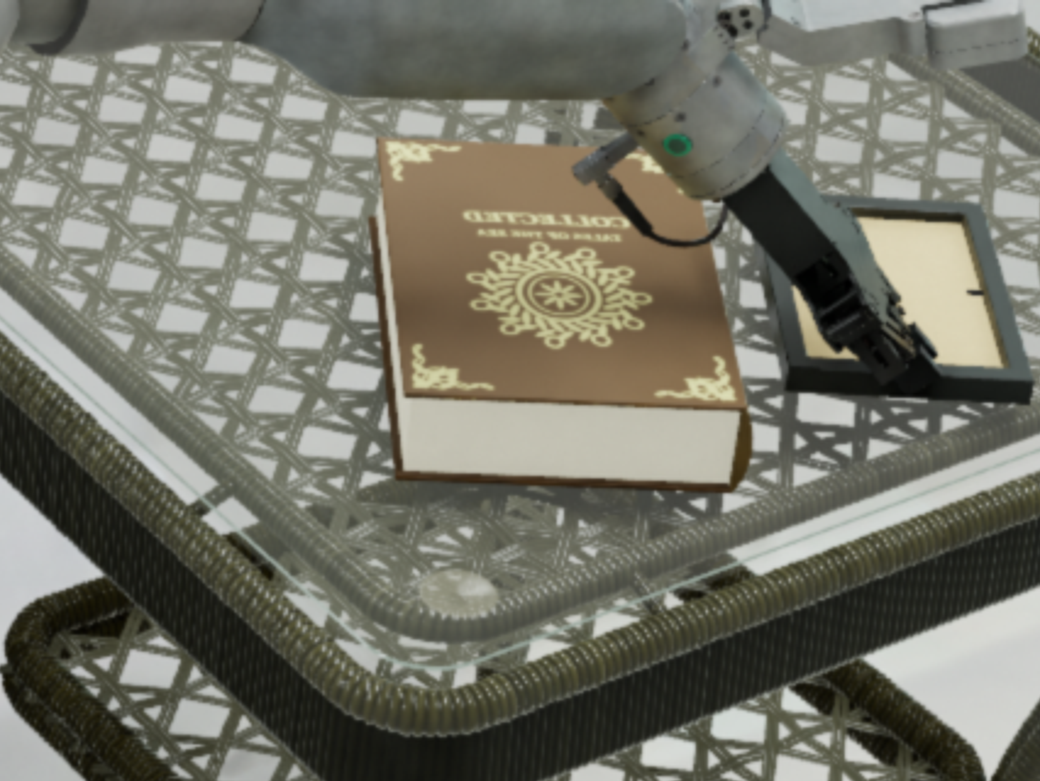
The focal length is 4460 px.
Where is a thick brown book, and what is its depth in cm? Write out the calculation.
Location: (599, 379)
Edge pixels: (378, 308), (729, 322)
Size in pixels = √((729 - 378)² + (322 - 308)²) = 351 px
Actual size ≈ 16.5 cm
Depth = focal length × actual size / size in pixels = 4460 × 16.5 / 351 = 209.7 cm
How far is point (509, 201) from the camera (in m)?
2.051
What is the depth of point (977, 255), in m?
2.094
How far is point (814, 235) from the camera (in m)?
1.941
